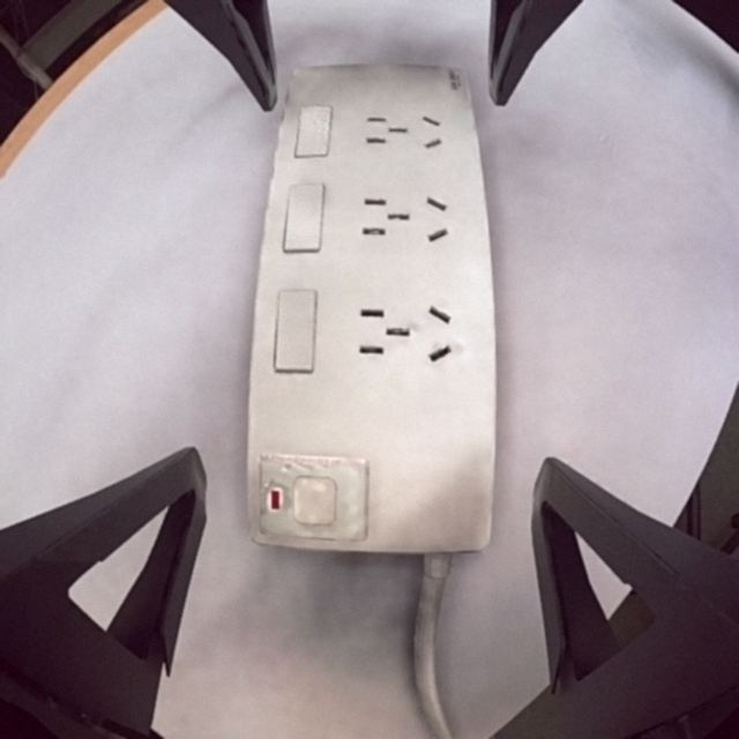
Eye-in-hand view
measured depth of the spot at pixel (366, 254): 0.134 metres
the white power strip at (397, 139) to the spot at pixel (189, 549) dist: 0.164 metres
camera-to-white power strip at (397, 139) distance: 0.139 metres
the white power cord at (434, 718)–the spot at pixel (371, 473) distance: 0.129 metres
